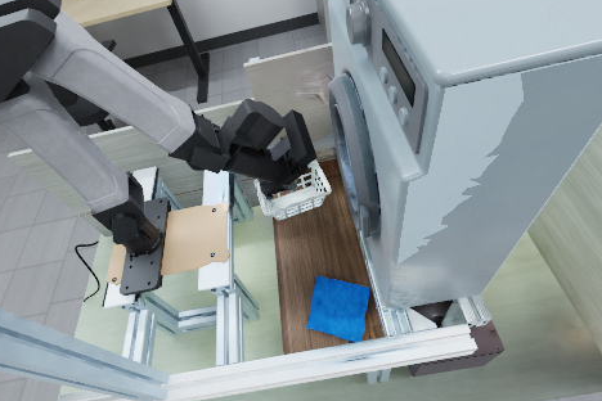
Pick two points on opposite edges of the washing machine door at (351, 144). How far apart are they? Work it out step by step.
Real size ≈ 22.6 cm
Endpoints: (338, 74), (370, 235)
Apparent size = √((370 - 338)² + (235 - 74)²) = 164 px
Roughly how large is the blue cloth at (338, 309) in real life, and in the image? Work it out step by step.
Real size ≈ 10.1 cm
Endpoints: (333, 335), (345, 281)
Apparent size = √((345 - 333)² + (335 - 281)²) = 55 px
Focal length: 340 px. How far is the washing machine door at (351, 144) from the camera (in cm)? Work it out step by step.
Distance from the camera = focal length × real size / apparent size = 340 × 22.6 / 164 = 46.9 cm
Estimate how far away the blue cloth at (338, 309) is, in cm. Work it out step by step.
Distance from the camera = focal length × real size / apparent size = 340 × 10.1 / 55 = 62.4 cm
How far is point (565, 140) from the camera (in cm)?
27.8
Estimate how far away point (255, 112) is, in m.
0.492
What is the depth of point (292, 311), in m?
0.637
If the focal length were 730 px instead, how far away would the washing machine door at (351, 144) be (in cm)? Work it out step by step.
Distance from the camera = focal length × real size / apparent size = 730 × 22.6 / 164 = 100.6 cm
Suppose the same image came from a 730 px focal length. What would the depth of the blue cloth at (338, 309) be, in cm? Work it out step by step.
Distance from the camera = focal length × real size / apparent size = 730 × 10.1 / 55 = 134.1 cm
